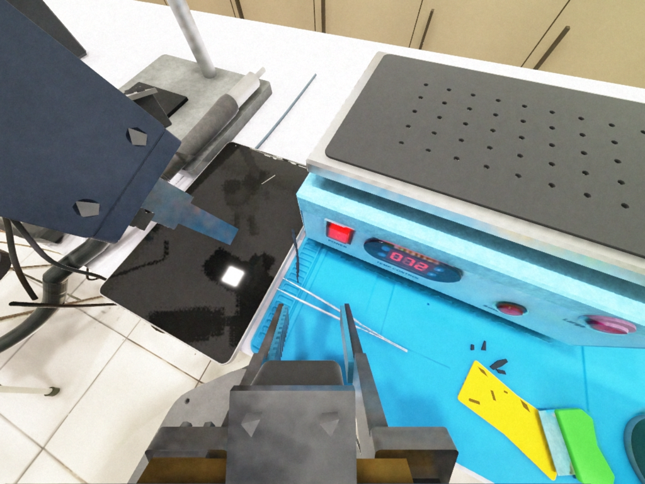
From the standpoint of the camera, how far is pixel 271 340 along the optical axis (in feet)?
0.38

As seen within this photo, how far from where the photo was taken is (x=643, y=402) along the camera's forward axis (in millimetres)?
165

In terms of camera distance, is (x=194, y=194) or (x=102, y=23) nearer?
(x=194, y=194)

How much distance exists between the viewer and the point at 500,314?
178 millimetres

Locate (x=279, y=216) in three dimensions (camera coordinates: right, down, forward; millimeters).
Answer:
(-52, -31, 242)

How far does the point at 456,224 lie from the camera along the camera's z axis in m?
0.14

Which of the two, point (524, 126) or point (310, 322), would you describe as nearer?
point (524, 126)

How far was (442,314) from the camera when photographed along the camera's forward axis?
197 millimetres

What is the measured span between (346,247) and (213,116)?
0.844ft

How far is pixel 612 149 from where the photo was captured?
129mm

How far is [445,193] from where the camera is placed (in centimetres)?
11.9

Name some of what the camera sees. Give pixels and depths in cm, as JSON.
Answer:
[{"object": "grey hose", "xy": [19, 336], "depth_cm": 24.3}, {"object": "hot air gun", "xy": [227, 104], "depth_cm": 28.4}, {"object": "folding chair", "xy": [39, 390], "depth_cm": 78.8}, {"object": "yellow card", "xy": [506, 418], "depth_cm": 16.2}, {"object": "green scraper", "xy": [562, 435], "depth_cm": 15.5}, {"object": "blue heating machine", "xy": [497, 215], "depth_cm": 11.3}]

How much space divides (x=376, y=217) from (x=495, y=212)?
0.07 m

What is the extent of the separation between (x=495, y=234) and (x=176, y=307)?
0.27m

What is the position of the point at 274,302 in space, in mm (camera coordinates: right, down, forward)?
(-49, 62, 206)

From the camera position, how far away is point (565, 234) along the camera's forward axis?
108mm

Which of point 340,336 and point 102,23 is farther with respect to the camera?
point 102,23

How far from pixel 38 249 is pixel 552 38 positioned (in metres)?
1.34
